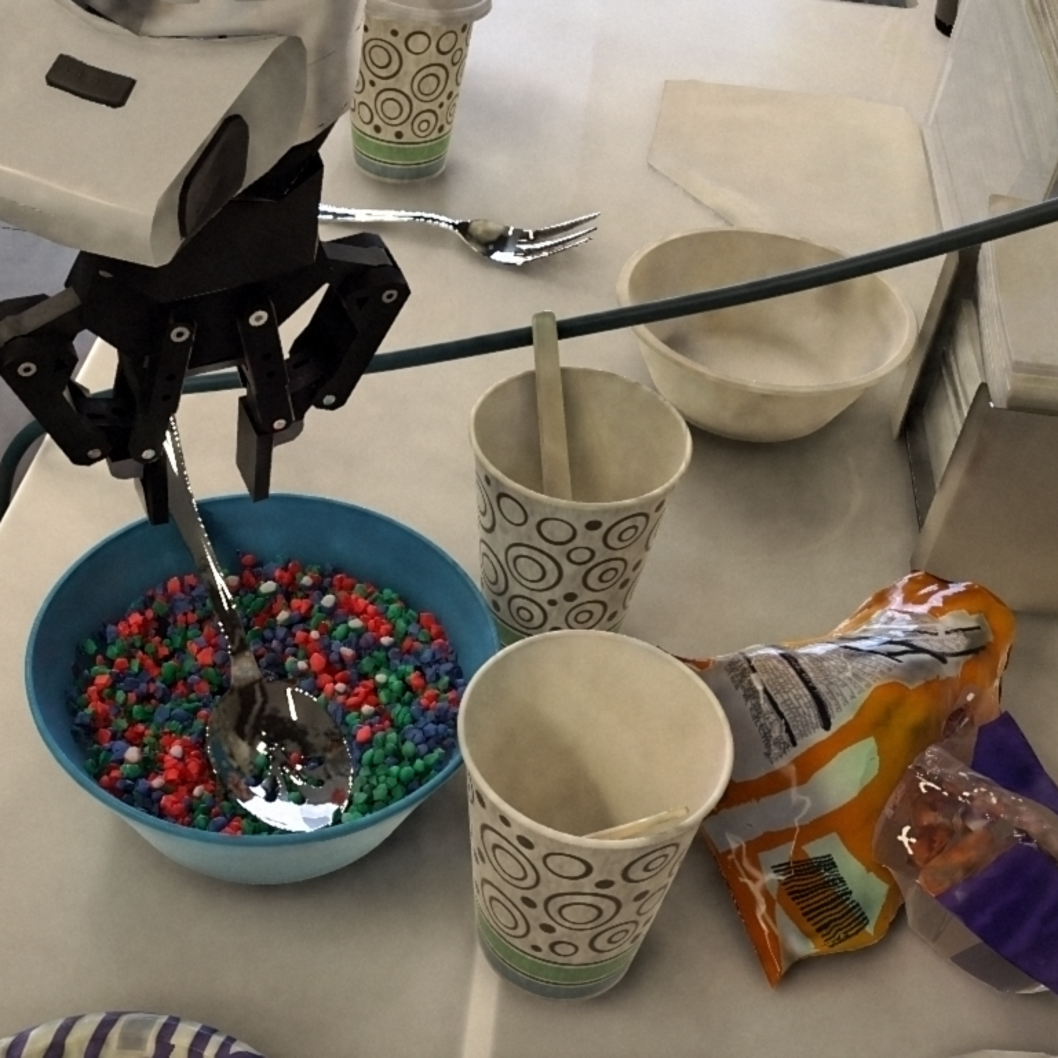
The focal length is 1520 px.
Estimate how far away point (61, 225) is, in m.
0.360
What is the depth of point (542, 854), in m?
0.469
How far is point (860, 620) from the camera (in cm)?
61.3
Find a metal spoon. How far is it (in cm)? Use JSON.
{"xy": [256, 711], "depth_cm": 58.5}
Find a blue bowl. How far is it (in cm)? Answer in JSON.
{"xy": [115, 572], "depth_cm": 60.9}
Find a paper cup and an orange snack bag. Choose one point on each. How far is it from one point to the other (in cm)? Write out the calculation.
Paper cup: at (528, 750), depth ≈ 54.4 cm
Orange snack bag: at (794, 791), depth ≈ 56.3 cm
Offset in the image plane ≈ 10.1 cm
Depth offset = 56.3 − 54.4 = 1.9 cm
Straight-line distance = √(offset in the image plane² + depth offset²) = √(10.1² + 1.9²) = 10.3 cm
